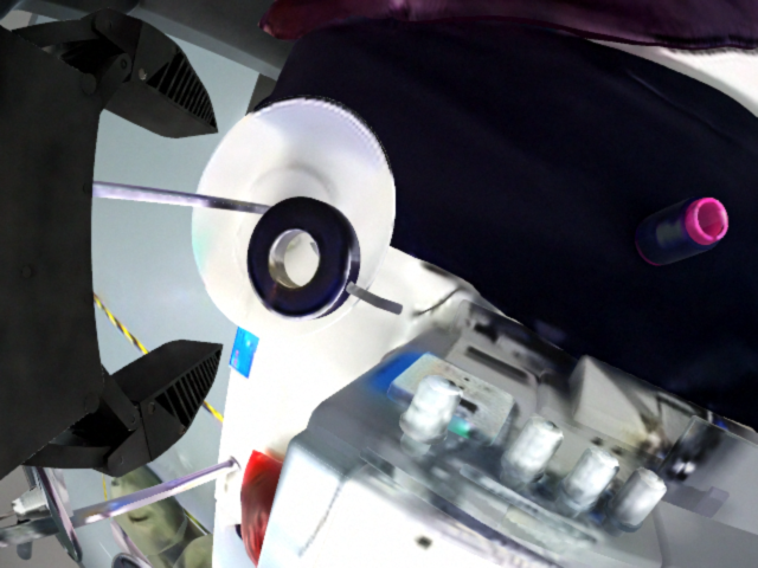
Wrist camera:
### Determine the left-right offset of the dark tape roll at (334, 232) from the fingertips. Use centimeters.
About 4.7cm to the right, I think.

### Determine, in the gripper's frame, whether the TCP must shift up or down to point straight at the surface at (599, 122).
In the gripper's frame, the vertical direction toward the surface at (599, 122) is up.

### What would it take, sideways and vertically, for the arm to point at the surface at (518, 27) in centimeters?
Needs 19.6cm to the right and 19.6cm up to point at the surface at (518, 27).

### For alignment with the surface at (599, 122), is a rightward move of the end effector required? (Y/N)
Y

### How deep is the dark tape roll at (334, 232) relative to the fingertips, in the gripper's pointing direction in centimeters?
It's 7.1cm.

